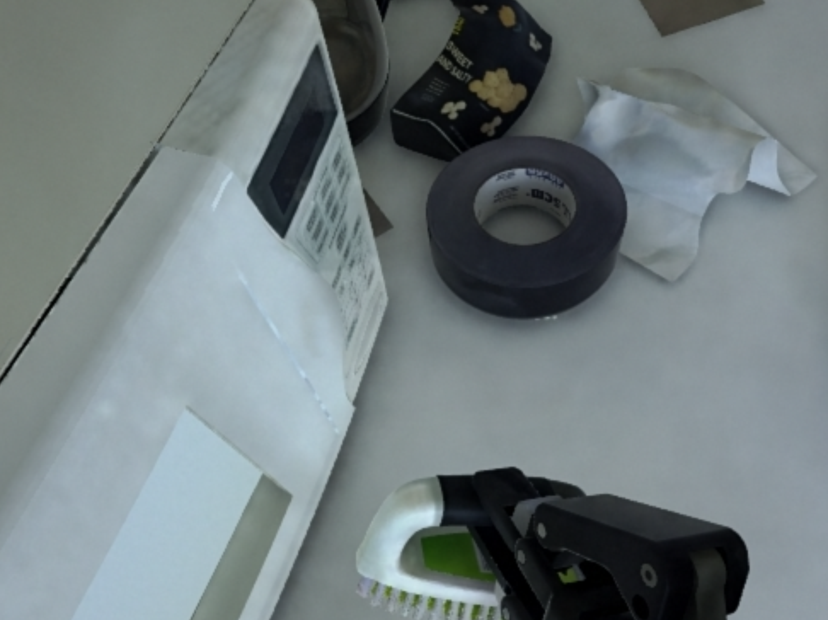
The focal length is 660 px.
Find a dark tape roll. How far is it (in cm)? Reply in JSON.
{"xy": [459, 206], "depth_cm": 52.5}
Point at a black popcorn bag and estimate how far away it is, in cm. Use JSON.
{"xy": [454, 113], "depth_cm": 58.2}
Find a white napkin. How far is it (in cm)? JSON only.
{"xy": [648, 140], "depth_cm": 54.3}
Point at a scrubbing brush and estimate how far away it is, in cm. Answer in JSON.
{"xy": [411, 532], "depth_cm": 26.1}
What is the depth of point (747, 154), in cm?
47.7
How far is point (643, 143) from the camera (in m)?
0.548
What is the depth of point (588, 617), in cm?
20.3
